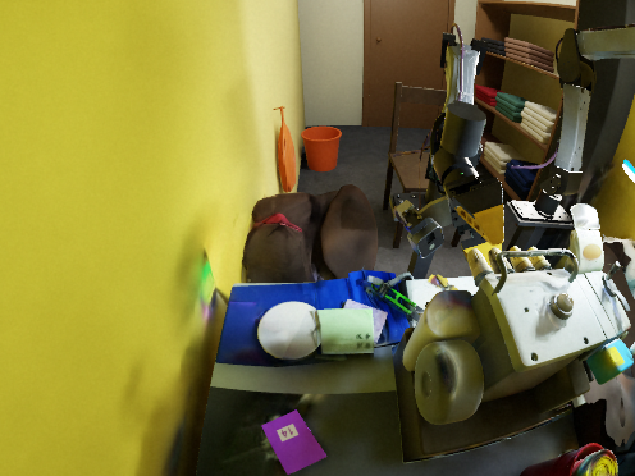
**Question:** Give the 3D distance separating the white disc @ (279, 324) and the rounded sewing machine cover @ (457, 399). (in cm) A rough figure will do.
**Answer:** approx 28 centimetres

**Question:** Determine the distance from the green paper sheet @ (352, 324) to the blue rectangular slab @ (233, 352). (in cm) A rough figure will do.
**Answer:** I'd say 18 centimetres.

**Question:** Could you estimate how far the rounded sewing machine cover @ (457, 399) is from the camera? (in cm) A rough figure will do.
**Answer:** About 18 centimetres from the camera.

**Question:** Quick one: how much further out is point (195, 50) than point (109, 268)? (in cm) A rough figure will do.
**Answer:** 15 centimetres farther.

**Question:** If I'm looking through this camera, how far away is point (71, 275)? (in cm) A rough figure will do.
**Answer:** Close to 17 centimetres.

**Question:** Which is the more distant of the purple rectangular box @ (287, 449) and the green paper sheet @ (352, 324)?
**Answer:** That would be the green paper sheet.

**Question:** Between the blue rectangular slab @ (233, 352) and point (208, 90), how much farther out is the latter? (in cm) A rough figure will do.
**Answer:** by 7 centimetres

